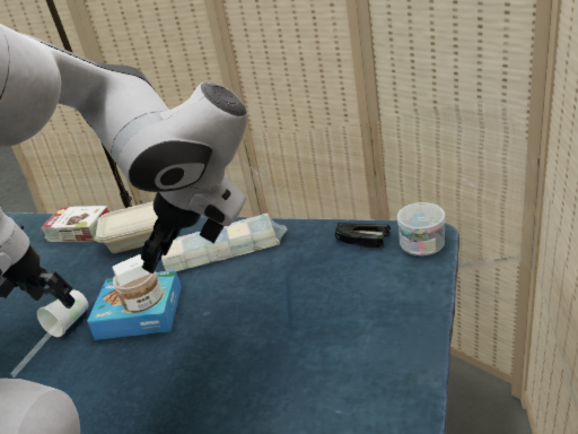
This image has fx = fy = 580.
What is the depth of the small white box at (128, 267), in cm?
113.4
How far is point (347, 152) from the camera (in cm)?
175.3
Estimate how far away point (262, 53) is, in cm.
172.5
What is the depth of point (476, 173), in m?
1.474
